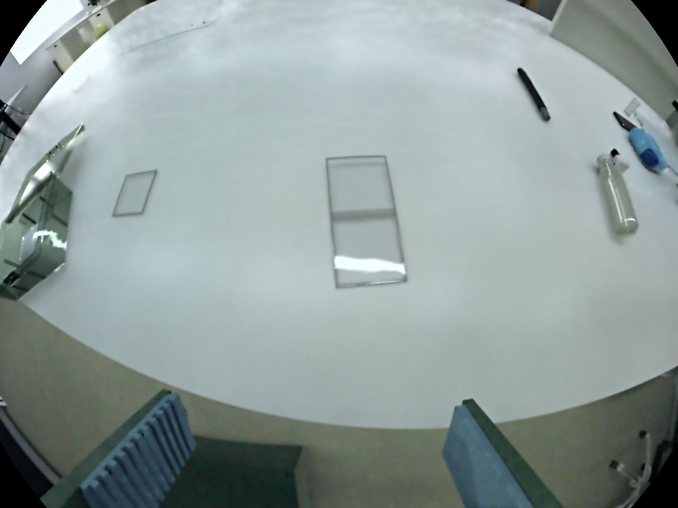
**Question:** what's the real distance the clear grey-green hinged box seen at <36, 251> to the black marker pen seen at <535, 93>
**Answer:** Approximately 63.5 cm.

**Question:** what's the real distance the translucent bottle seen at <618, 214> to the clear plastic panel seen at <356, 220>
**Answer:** Approximately 30.8 cm.

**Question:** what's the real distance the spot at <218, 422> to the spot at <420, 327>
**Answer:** Approximately 95.9 cm.

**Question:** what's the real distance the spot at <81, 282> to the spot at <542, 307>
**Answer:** Approximately 43.4 cm.

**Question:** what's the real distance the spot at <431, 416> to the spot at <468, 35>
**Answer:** Approximately 57.1 cm.

